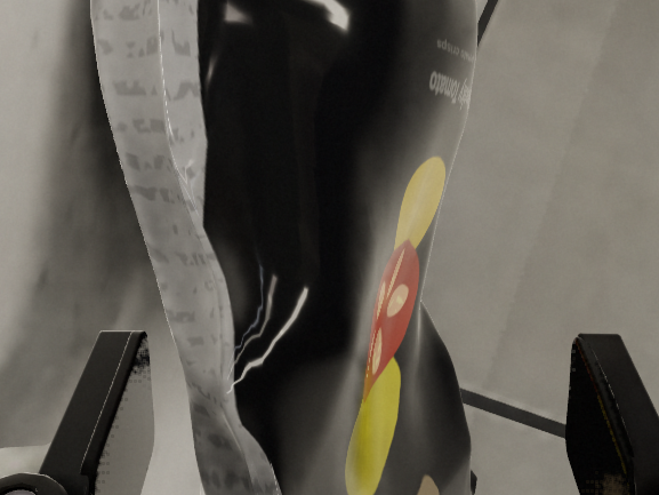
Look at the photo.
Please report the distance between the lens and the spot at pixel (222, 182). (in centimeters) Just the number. 14.3
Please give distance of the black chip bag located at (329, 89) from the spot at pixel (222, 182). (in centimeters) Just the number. 2.2
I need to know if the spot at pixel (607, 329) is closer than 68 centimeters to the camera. yes
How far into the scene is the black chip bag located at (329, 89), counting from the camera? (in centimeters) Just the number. 15.2
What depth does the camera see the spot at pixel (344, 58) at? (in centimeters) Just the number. 15.5
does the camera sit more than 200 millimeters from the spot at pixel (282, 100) no
